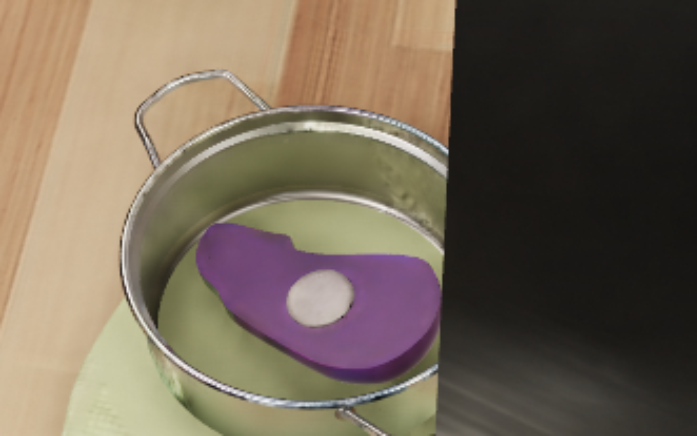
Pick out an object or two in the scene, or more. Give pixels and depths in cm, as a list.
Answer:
- silver metal container [319, 142]: 66.4 cm
- purple toy eggplant [344, 306]: 63.1 cm

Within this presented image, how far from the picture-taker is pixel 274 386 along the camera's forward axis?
0.639m

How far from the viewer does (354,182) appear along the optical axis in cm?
67.3

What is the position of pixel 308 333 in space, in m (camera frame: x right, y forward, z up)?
(-0.010, 0.630, -0.028)

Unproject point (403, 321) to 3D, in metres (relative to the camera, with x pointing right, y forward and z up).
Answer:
(0.013, 0.625, -0.025)

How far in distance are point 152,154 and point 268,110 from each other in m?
0.032

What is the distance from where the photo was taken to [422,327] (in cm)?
62.3

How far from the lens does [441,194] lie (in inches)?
25.84

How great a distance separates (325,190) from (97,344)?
0.075 metres

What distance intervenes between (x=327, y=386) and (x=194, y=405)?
1.37 inches

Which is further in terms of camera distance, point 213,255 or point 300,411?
point 213,255

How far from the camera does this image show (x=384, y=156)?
2.172 ft

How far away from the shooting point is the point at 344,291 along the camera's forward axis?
0.634m

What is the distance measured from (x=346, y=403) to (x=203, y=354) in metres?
0.058

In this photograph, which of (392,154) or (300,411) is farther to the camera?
(392,154)

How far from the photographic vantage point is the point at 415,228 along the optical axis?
0.671 metres

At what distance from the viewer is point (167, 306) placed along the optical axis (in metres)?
0.655
